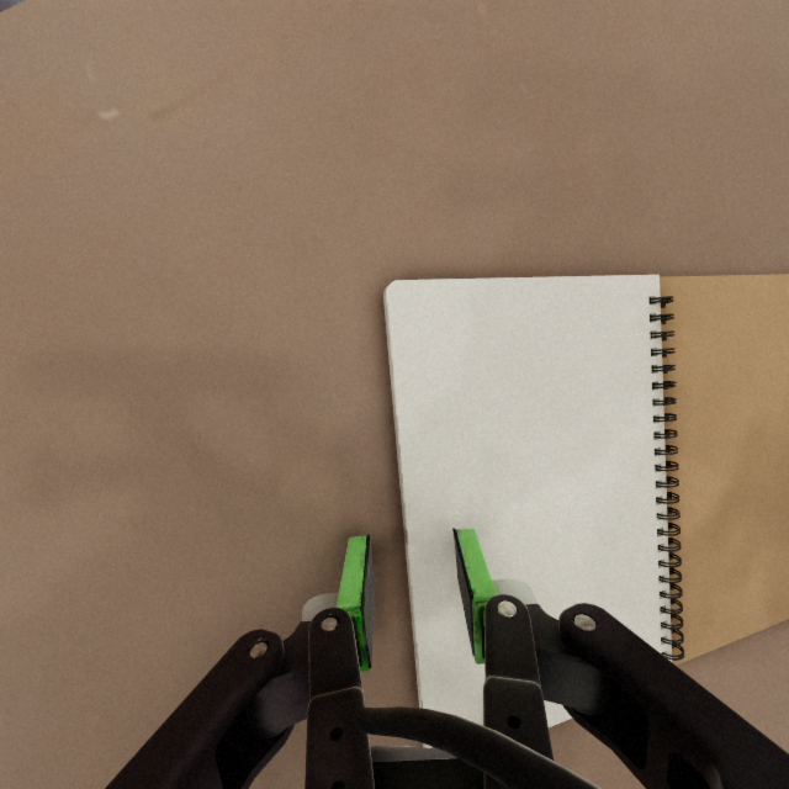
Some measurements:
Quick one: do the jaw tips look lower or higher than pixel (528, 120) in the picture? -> Lower
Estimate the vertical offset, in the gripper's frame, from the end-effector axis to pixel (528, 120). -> Up: 17.8 cm
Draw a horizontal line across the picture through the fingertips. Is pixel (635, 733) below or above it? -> Below
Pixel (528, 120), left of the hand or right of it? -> Right
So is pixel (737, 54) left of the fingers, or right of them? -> Right
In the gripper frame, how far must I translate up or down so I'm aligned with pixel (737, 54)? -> Up: 22.8 cm
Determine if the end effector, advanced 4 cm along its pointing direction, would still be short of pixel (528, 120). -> Yes
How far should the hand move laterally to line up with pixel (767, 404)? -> Right: 20.9 cm
